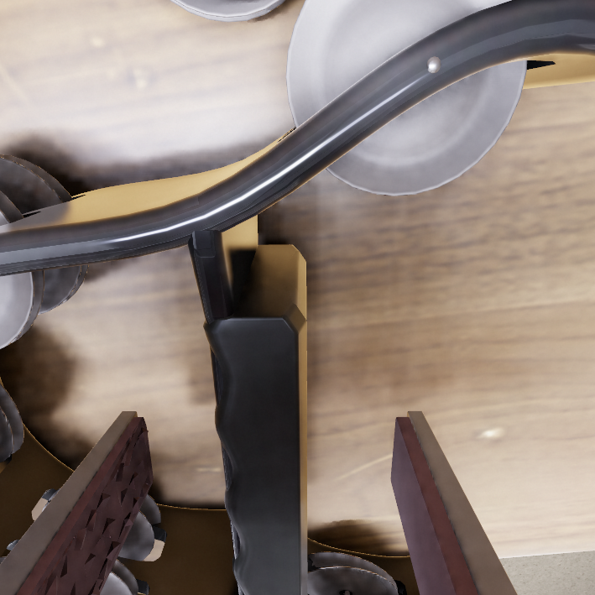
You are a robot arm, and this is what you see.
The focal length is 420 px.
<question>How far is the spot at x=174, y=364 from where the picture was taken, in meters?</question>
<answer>0.122 meters</answer>
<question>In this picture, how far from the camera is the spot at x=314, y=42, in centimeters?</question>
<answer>6.5 centimeters</answer>
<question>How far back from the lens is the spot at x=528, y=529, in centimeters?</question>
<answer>14.8 centimeters</answer>
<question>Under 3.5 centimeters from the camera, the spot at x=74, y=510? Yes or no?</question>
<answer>no</answer>
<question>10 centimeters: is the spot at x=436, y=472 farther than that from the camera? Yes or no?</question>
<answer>no</answer>
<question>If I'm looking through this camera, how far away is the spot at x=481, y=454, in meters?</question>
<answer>0.134 meters</answer>
